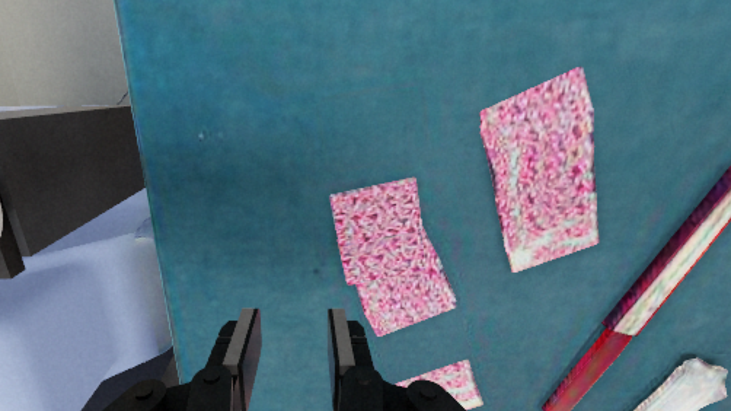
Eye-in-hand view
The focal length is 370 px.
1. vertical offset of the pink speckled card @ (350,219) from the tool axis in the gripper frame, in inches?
1.1 in down
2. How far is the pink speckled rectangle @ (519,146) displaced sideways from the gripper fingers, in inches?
8.0 in right
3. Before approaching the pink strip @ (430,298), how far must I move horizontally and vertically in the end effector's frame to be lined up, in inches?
5.5 in right, then 4.7 in down
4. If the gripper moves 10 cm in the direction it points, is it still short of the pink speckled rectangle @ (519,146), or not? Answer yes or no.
Yes
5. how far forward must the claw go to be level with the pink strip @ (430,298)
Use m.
0.232 m
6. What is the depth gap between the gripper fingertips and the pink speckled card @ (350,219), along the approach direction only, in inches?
9.1 in
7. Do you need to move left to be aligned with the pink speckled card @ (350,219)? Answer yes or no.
No
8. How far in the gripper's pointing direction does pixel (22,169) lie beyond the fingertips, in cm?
26.2 cm
